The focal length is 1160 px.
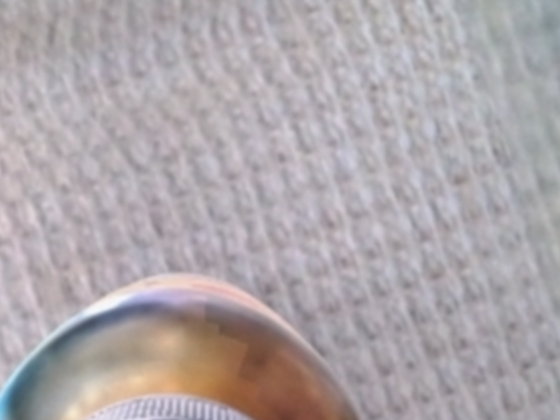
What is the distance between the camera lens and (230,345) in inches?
6.67

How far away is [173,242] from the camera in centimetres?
33.7

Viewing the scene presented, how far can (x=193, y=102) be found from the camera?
0.338 metres

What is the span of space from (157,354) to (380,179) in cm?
18.5

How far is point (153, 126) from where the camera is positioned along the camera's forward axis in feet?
1.105

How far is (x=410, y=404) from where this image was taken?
344 millimetres

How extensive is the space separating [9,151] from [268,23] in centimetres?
8.4

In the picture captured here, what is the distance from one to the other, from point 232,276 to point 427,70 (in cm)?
8.2

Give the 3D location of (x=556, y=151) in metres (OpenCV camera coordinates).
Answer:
(0.080, -0.017, 0.348)

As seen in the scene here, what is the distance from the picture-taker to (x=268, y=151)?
0.340 meters

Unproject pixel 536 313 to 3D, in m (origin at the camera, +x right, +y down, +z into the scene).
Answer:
(0.074, 0.030, 0.347)

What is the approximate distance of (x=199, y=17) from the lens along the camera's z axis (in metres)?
0.338

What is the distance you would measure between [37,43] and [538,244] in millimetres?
157

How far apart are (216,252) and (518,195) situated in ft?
0.293

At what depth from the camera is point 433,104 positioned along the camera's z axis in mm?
344

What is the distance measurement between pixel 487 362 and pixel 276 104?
0.097 m

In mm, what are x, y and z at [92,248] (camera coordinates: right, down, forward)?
(-55, 11, 335)

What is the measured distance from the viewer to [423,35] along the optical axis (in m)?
0.344
